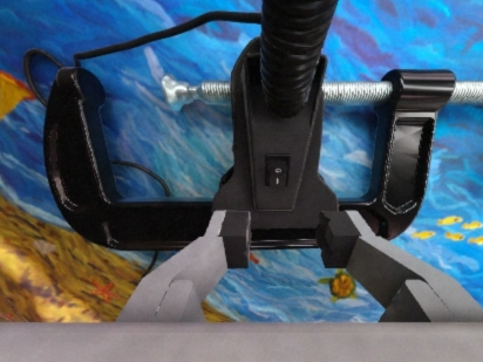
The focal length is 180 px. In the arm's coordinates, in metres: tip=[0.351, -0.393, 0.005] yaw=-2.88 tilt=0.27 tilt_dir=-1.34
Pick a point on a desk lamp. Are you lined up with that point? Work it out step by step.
Desk lamp: pixel (263, 171)
Spot straight below the gripper: (277, 197)
Offset right in the picture: about -0.010 m
Offset up in the picture: about 0.017 m
Picture right, in the arm's axes = (cos(yaw), sin(yaw)) = (cos(-2.88), sin(-2.88)) = (-0.966, -0.259)
Picture up, in the arm's axes = (-sin(yaw), cos(yaw)) = (0.259, -0.966)
Move = offset right * picture right + offset up * picture up = -0.010 * (-0.966, -0.259) + 0.017 * (0.259, -0.966) = (0.014, -0.014) m
Target = tip + move = (0.351, -0.393) + (0.014, -0.014) = (0.365, -0.407) m
Distance to move = sqrt(0.014^2 + (-0.014)^2) = 0.01980 m
Lined up (within 0.02 m)? 0.01980 < 0.02, so yes
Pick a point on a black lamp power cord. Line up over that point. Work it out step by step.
Black lamp power cord: pixel (222, 14)
Spot straight below the gripper: (277, 197)
Offset right in the picture: about -0.029 m
Offset up in the picture: about 0.094 m
Picture right, in the arm's axes = (cos(yaw), sin(yaw)) = (cos(-2.88), sin(-2.88)) = (-0.966, -0.259)
Picture up, in the arm's axes = (-sin(yaw), cos(yaw)) = (0.259, -0.966)
Move = offset right * picture right + offset up * picture up = -0.029 * (-0.966, -0.259) + 0.094 * (0.259, -0.966) = (0.052, -0.083) m
Target = tip + move = (0.351, -0.393) + (0.052, -0.083) = (0.403, -0.476) m
Distance to move = sqrt(0.052^2 + (-0.083)^2) = 0.098 m
Already lined up (within 0.02 m)? 0.098 >= 0.02, so no
